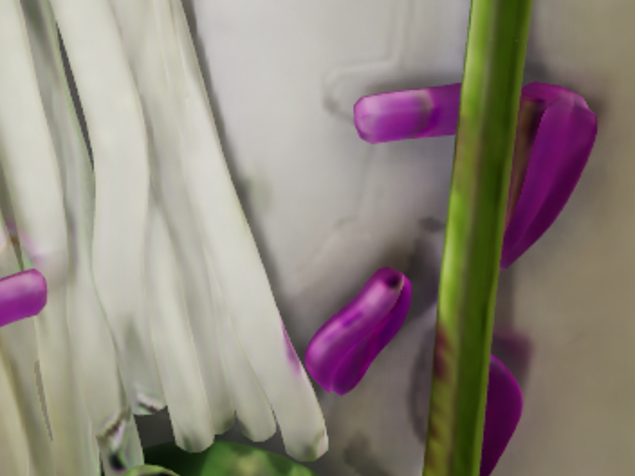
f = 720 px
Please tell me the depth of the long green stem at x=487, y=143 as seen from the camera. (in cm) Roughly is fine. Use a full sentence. Seen from the camera, the long green stem at x=487, y=143 lies at a depth of 10 centimetres.
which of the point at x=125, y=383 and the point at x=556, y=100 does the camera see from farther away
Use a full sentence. Depth comparison of the point at x=125, y=383 and the point at x=556, y=100: the farther is the point at x=125, y=383.
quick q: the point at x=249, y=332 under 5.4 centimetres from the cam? No
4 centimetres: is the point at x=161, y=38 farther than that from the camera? Yes
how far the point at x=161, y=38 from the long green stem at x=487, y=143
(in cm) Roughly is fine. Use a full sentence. As the crow flies, the point at x=161, y=38 to the long green stem at x=487, y=143 is 5 centimetres.
